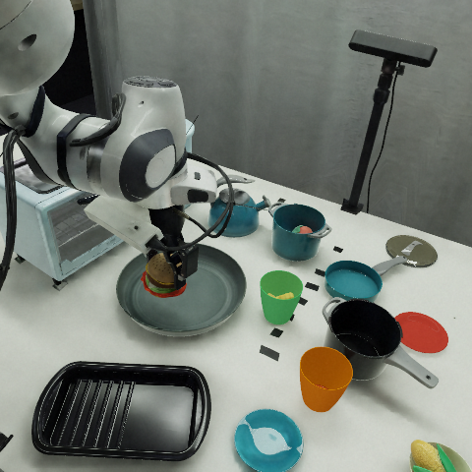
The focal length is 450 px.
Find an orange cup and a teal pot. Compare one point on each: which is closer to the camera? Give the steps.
Orange cup: at (336, 374), depth ≈ 71.5 cm
Teal pot: at (282, 239), depth ≈ 96.9 cm
Depths: 71.5 < 96.9
Closer: orange cup
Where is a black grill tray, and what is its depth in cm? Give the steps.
Position in the image: (176, 424)
Opposite edges: (35, 406), (210, 415)
Size in the image = √((210 − 35)² + (415 − 406)²) = 175 px
Actual size ≈ 25.8 cm
Depth = focal length × actual size / size in the image = 450 × 25.8 / 175 = 66.3 cm
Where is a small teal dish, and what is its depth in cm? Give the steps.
Position in the image: (257, 432)
Opposite edges: (234, 440), (302, 440)
Size in the image = 302 − 234 = 68 px
Actual size ≈ 9.9 cm
Depth = focal length × actual size / size in the image = 450 × 9.9 / 68 = 65.5 cm
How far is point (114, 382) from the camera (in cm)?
73.6
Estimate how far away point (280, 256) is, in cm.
99.9
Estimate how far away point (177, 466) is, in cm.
63.3
